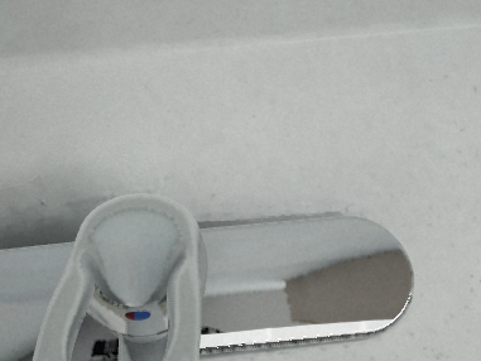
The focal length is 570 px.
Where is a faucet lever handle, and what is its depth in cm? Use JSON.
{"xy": [130, 294], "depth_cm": 16.7}
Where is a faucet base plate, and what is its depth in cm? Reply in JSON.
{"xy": [260, 306], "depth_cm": 25.8}
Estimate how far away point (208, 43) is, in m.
0.32
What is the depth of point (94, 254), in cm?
16.8
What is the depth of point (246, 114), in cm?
31.2
